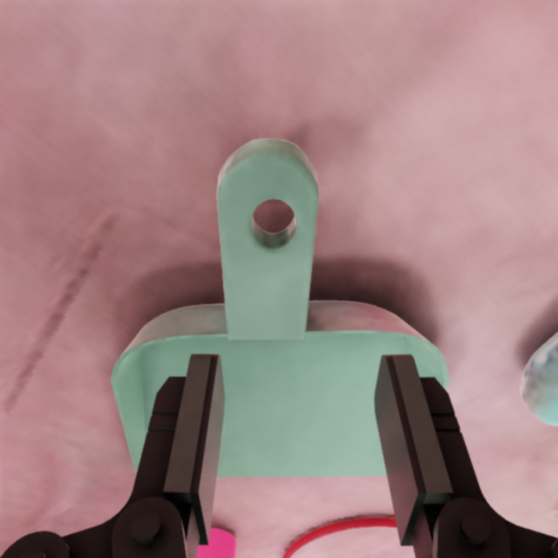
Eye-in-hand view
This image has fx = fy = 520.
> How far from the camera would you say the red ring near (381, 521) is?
0.310 m
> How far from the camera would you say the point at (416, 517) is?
0.103 m
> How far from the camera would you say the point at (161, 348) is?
0.224 m
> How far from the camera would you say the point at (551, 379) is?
0.208 m
